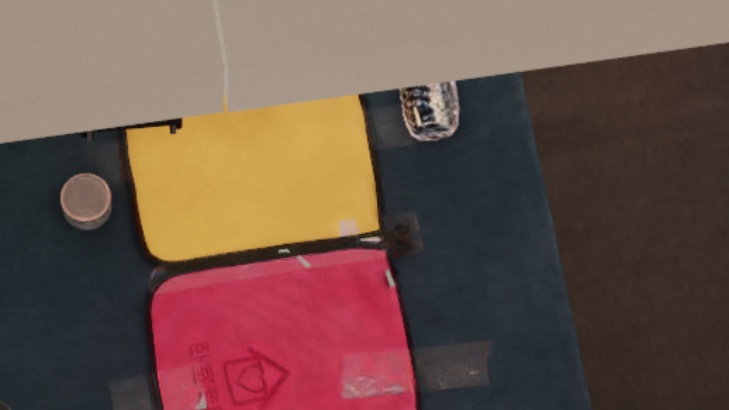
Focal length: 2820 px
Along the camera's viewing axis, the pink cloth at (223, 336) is 331cm out.
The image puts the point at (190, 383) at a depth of 329cm.
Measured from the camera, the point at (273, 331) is 331cm away.
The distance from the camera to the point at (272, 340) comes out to 331cm.
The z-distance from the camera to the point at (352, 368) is 330cm.
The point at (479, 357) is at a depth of 332cm.
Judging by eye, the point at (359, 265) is 335cm from the camera.
